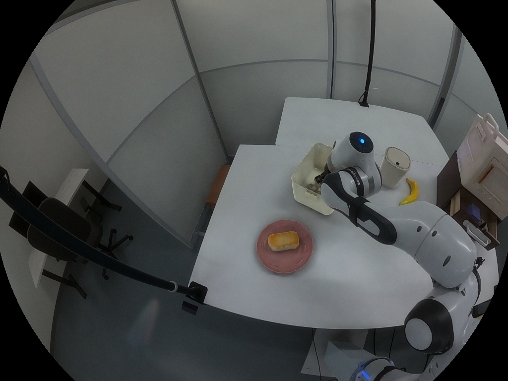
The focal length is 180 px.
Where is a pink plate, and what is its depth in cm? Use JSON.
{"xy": [291, 260], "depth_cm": 58.0}
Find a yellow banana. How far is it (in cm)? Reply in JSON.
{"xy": [415, 195], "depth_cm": 57.2}
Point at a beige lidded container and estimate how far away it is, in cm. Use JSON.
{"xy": [391, 171], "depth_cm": 59.4}
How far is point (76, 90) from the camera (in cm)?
40.4
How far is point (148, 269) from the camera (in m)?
1.412
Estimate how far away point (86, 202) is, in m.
1.112
